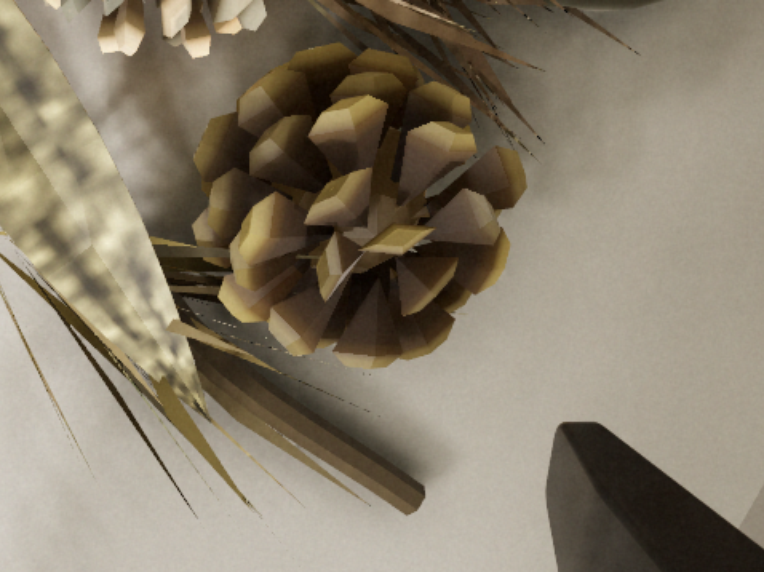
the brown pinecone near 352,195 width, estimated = 5 cm
